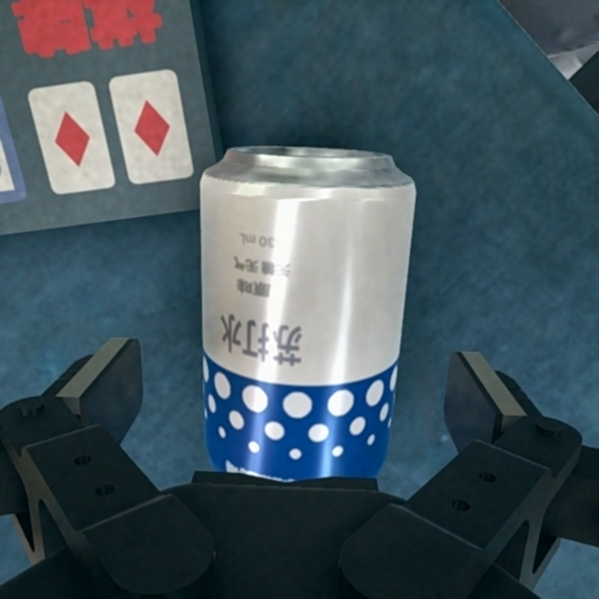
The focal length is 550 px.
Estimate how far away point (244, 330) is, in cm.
15.2
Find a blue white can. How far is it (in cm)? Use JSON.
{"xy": [297, 340], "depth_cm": 14.8}
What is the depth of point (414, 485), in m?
0.239
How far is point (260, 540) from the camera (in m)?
0.077
